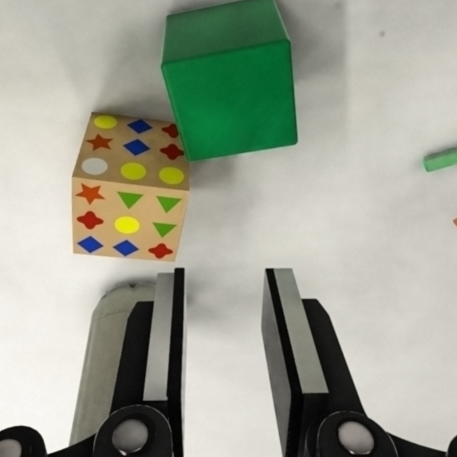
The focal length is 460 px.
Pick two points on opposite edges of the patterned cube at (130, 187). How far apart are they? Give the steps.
Real size ≈ 7.4 cm
Edge pixels: (123, 258), (137, 117)
Apparent size = √((137 − 123)² + (258 − 117)²) = 142 px
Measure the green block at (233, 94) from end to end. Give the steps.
Real size ≈ 6.7 cm
Edge pixels: (215, 5), (245, 152)
Apparent size = √((245 − 215)² + (152 − 5)²) = 150 px
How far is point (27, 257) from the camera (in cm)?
32.1
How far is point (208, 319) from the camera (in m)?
0.375
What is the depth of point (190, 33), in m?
0.189
